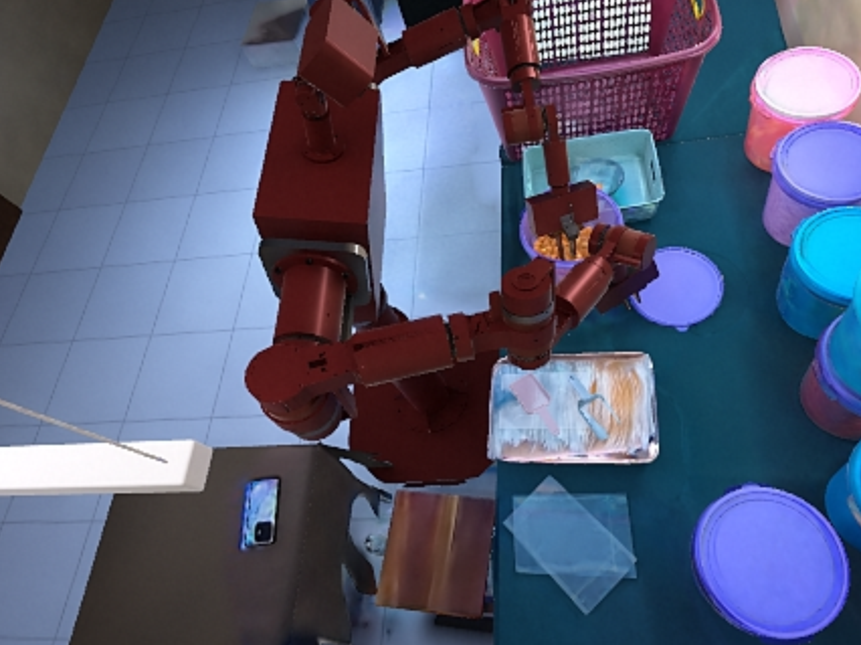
Query: How long is the loose clear bag at (562,544), as best you can tell? In millimetres, please.
Result: 223 millimeters
Query: Before I do anything, I need to know how wide the loose clear bag at (562,544) is. In millimetres, please.
Result: 137 millimeters
